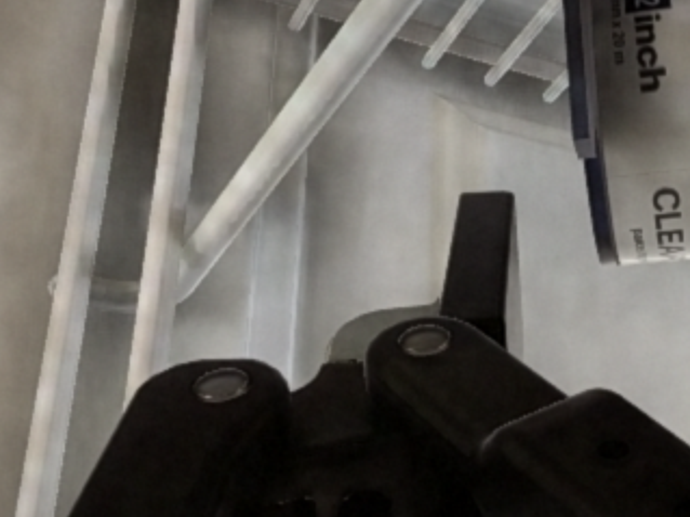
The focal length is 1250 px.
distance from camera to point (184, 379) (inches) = 4.6
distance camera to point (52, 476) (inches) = 7.0
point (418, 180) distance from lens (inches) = 9.4
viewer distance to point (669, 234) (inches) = 7.4
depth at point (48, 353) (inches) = 7.3
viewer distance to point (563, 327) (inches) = 9.0
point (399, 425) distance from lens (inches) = 4.5
